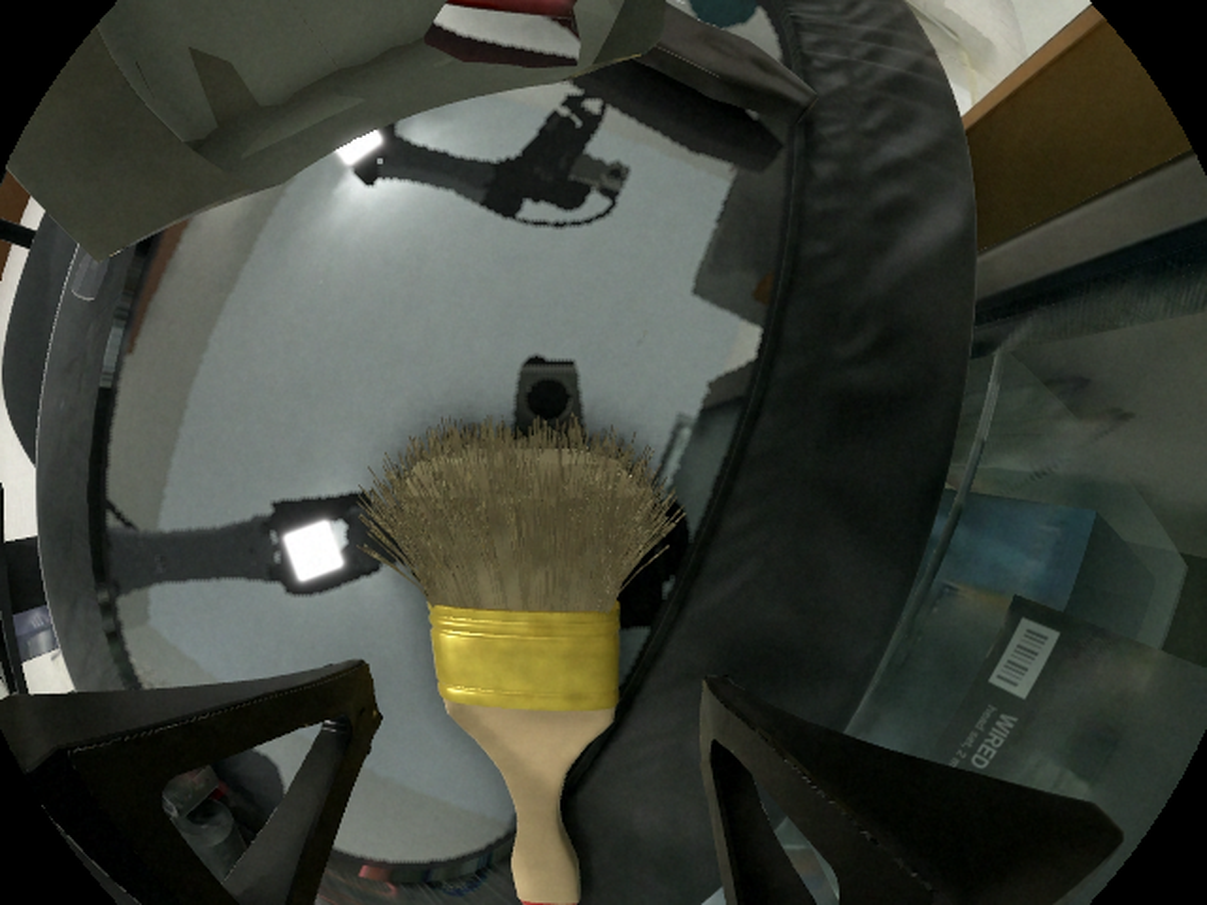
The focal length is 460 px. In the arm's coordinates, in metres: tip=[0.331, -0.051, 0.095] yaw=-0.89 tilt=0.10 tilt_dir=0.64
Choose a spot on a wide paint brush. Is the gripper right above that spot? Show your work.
Wide paint brush: pixel (538, 547)
Spot straight below the gripper: (540, 662)
Offset right in the image: about 0.001 m
Offset up in the image: about 0.030 m
Image right, in the arm's axes = (cos(yaw), sin(yaw)) = (cos(-0.89), sin(-0.89)) = (0.629, -0.777)
Image up, in the arm's axes = (-sin(yaw), cos(yaw)) = (0.777, 0.629)
Move = offset right * image right + offset up * image up = 0.001 * (0.629, -0.777) + 0.030 * (0.777, 0.629) = (0.024, 0.018) m
New position = tip + move = (0.331, -0.051) + (0.024, 0.018) = (0.355, -0.033) m
Distance to move = sqrt(0.024^2 + 0.018^2) = 0.030 m
Lined up (within 0.02 m)? 0.030 >= 0.02, so no
